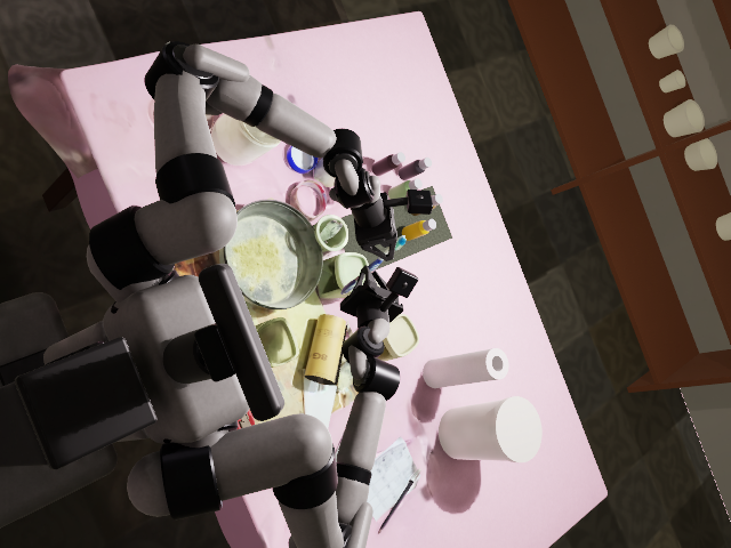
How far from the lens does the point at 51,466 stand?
0.85 m

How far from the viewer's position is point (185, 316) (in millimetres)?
972

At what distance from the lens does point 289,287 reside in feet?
5.51

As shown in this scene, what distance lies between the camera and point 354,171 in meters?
1.25

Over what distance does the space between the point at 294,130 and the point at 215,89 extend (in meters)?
0.13

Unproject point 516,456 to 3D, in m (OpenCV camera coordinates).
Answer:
(0.325, 0.392, 1.698)

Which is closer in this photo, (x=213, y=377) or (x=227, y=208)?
(x=213, y=377)

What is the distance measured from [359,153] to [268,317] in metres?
0.52

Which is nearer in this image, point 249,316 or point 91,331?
point 249,316

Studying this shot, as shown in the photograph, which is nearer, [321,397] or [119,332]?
[119,332]

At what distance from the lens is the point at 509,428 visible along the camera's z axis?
1703mm

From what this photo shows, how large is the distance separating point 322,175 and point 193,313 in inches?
33.57

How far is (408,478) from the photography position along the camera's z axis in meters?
1.76

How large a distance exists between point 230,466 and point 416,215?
1074 mm

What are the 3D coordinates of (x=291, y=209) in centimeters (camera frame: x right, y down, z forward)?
(-15.5, -13.6, 166.0)

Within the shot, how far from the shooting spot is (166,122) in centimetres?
101.1

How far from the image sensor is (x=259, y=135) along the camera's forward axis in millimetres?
1667
